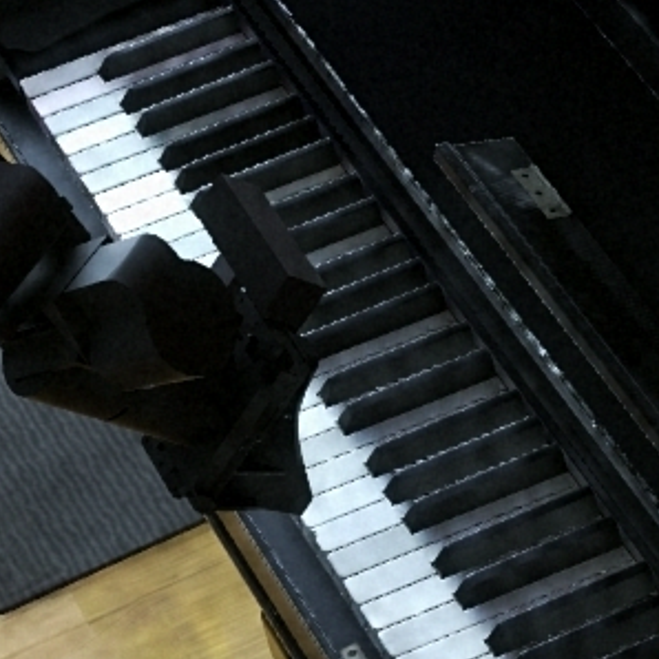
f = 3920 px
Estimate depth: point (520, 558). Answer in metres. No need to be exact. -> 2.1 m
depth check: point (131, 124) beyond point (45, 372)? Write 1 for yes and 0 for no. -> 1
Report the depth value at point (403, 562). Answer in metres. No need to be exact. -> 2.1 m
